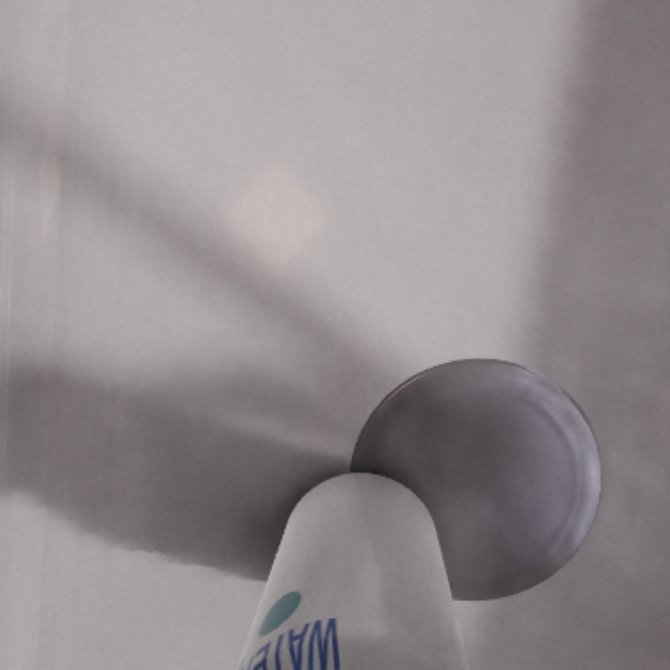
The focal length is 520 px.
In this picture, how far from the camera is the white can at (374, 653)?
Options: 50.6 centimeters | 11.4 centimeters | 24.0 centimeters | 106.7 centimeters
11.4 centimeters
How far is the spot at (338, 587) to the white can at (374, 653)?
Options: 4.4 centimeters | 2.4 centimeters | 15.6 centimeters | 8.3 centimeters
2.4 centimeters
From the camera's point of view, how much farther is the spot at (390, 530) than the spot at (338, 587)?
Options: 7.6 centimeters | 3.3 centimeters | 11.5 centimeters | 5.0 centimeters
3.3 centimeters
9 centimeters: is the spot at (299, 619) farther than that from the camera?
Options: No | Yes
Yes
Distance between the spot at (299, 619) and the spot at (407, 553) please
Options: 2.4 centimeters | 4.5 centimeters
4.5 centimeters
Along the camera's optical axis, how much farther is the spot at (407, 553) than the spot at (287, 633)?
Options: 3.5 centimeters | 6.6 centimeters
3.5 centimeters
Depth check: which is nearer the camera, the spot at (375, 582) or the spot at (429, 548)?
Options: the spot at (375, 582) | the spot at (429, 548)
the spot at (375, 582)
